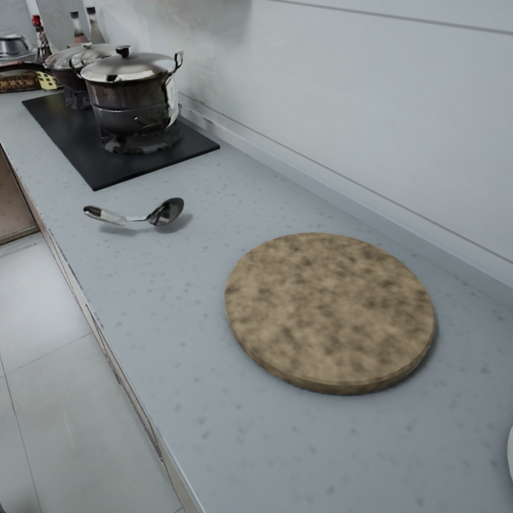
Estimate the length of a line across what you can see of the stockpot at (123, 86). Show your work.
Real size ~ 23.1 cm
Opposite edges: (120, 135), (127, 45)
Size in pixels = sqrt((127 - 120)**2 + (135 - 45)**2) = 90 px
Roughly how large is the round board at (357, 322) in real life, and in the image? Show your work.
Real size ~ 31.9 cm
Opposite edges: (227, 279), (429, 346)
Size in pixels = sqrt((429 - 227)**2 + (346 - 279)**2) = 213 px
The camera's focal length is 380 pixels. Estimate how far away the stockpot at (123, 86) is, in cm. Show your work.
Depth = focal length * real size / size in pixels = 380 * 23.1 / 90 = 97.5 cm
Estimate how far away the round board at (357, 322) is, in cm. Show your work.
Depth = focal length * real size / size in pixels = 380 * 31.9 / 213 = 56.9 cm
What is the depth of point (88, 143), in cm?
116.6
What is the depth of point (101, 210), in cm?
78.4
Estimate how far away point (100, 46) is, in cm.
139.3
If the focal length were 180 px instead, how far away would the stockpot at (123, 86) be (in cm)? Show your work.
Depth = focal length * real size / size in pixels = 180 * 23.1 / 90 = 46.2 cm
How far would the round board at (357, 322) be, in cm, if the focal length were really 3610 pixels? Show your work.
Depth = focal length * real size / size in pixels = 3610 * 31.9 / 213 = 540.7 cm
